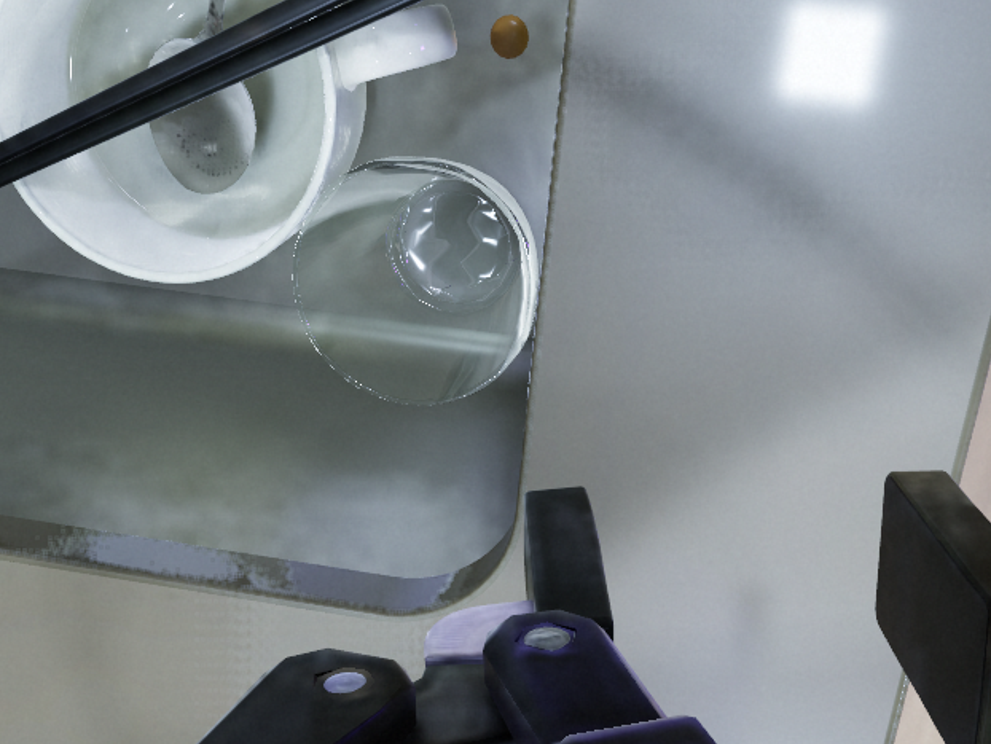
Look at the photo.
Tell me the sideways offset of the black utensil @ x=228, y=70 relative to the end effector. (in inches) Roughly is fine. Return JSON. Count right as positive. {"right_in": -4}
Tool tip moves 5 in along its heading. Still short of the small glass @ x=383, y=276 afterwards? Return JSON. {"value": true}
if the hand moves 5 in straight ahead, does it still fall short of the black utensil @ x=228, y=70
Return JSON. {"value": true}
Where is the point at x=849, y=303 left-right relative to the gripper fingers, and how far? (in inches) Roughly is fine. Return JSON. Positive means right. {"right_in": 2}
Estimate how much forward motion is left before the fingertips draw even with the point at x=849, y=303. (in inches) Roughly is fine. Return JSON. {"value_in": 5}
